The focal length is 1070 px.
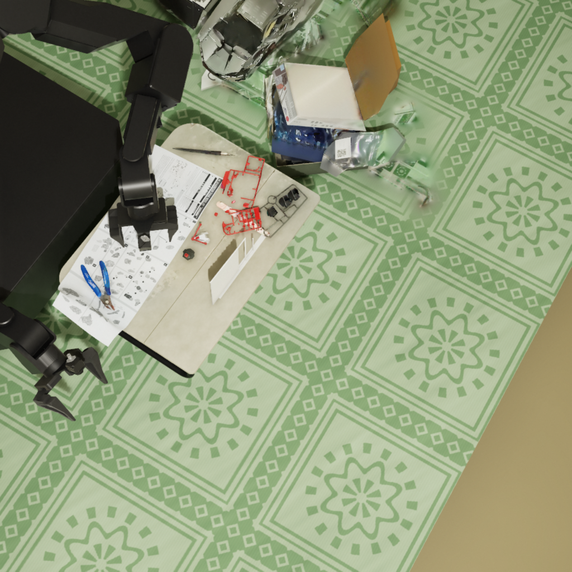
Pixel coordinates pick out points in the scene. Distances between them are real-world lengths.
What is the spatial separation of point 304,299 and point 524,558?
0.780 m

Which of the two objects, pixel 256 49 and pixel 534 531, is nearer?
pixel 534 531

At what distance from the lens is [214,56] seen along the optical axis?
2.744m

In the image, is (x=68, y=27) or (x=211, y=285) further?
(x=211, y=285)

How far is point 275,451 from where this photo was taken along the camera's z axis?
2444 millimetres

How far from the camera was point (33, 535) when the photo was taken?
2.358m

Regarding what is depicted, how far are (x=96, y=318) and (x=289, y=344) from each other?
0.495m

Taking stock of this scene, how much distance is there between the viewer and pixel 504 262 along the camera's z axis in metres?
2.637

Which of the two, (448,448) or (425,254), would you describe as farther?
(425,254)

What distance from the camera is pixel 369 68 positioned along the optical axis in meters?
2.718

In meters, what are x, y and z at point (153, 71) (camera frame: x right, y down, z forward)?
(-0.271, -0.439, 2.185)

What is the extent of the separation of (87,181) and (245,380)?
1.921 feet

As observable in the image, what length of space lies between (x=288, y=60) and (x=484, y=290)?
80.7 centimetres

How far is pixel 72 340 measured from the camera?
2529 millimetres

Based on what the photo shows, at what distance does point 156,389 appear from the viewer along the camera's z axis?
249.0 centimetres

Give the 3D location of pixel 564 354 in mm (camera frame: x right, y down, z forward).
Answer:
(666, 164, 2555)

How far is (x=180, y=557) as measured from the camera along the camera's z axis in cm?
234.9
